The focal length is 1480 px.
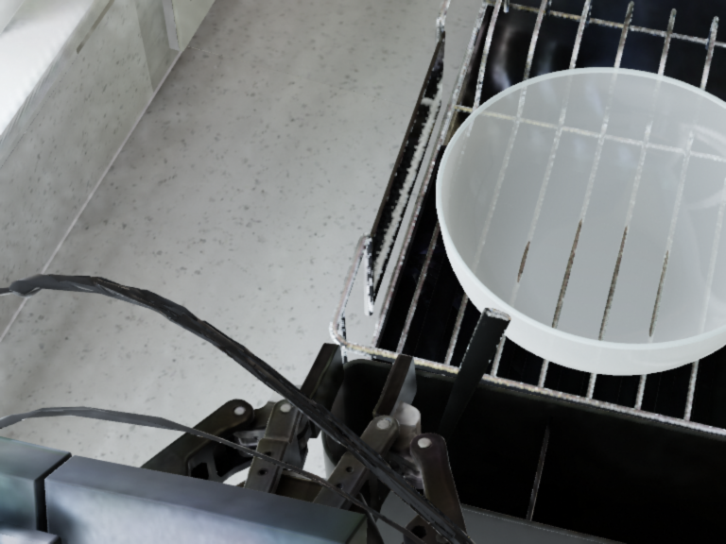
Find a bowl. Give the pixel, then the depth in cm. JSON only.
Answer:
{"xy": [621, 149], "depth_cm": 82.9}

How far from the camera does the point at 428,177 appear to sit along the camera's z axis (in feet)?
2.77

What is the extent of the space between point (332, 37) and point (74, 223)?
23.1 cm

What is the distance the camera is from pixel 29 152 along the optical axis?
86.2 centimetres

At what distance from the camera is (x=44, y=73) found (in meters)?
0.79

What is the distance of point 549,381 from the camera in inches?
31.53

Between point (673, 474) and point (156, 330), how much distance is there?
35.5 cm

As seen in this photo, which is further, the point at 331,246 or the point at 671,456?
the point at 331,246

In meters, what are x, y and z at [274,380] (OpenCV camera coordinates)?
(-0.029, 0.035, 0.477)

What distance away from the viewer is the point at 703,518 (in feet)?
2.26

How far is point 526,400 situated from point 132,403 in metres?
0.30

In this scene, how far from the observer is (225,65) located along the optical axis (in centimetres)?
102.4

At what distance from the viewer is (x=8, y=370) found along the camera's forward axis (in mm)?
879

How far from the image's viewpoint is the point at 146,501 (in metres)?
0.44

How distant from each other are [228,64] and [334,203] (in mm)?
144

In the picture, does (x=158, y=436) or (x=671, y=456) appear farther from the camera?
(x=158, y=436)

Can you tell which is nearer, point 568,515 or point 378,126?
point 568,515

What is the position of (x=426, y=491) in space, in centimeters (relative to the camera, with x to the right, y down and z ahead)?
(2.4, 8.2, 55.2)
